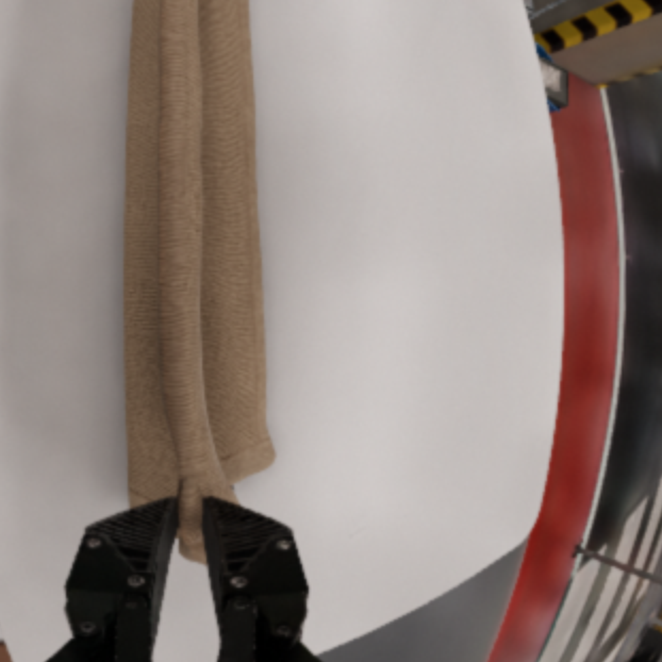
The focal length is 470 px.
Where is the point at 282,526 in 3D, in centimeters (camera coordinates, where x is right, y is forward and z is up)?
(-1.4, 16.1, -7.0)

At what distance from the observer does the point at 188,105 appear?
0.168 m

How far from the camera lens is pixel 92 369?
24.2cm

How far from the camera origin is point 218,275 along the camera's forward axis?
0.267 metres

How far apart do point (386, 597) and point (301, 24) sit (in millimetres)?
494

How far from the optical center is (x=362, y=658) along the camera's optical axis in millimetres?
1638

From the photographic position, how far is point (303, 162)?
30.1 centimetres

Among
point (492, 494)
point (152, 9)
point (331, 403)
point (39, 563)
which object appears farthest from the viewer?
point (492, 494)

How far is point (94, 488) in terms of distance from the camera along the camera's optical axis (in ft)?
0.824

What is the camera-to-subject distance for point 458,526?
0.454 m

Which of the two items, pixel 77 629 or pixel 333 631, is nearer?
pixel 77 629

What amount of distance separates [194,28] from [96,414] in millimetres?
213

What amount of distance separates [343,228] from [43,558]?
0.298 meters

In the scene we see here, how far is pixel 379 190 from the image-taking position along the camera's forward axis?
34.0cm

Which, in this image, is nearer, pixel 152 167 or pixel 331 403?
pixel 152 167

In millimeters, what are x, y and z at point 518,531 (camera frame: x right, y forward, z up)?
(242, 533, -249)

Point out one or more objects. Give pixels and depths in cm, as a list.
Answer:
- long brown towel (207, 181): 25.2 cm

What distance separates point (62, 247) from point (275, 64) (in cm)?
18.6
